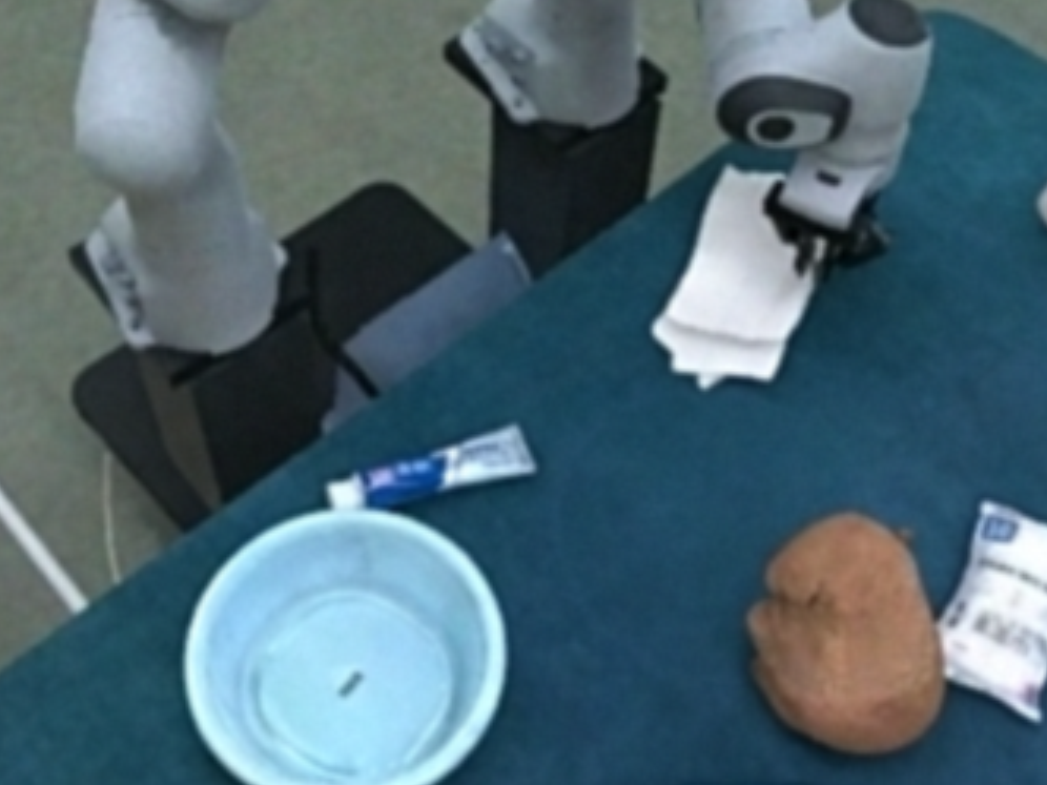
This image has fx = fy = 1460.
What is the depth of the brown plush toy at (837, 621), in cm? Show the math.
Actual size ≈ 19.4 cm
Edge pixels: (812, 523), (871, 753)
Apparent size = √((871 - 812)² + (753 - 523)²) = 237 px
Distance = focal length · actual size / apparent size = 1460 · 19.4 / 237 = 119.5 cm
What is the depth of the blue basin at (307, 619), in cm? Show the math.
Actual size ≈ 25.9 cm
Edge pixels: (186, 660), (503, 660)
Apparent size = 503 - 186 = 317 px
Distance = focal length · actual size / apparent size = 1460 · 25.9 / 317 = 119.3 cm
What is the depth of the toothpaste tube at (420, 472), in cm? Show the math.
Actual size ≈ 17.4 cm
Edge pixels: (353, 488), (526, 447)
Apparent size = √((526 - 353)² + (488 - 447)²) = 178 px
Distance = focal length · actual size / apparent size = 1460 · 17.4 / 178 = 142.7 cm
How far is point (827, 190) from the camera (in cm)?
128.0
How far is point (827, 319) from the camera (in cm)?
150.8
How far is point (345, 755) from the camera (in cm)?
123.7
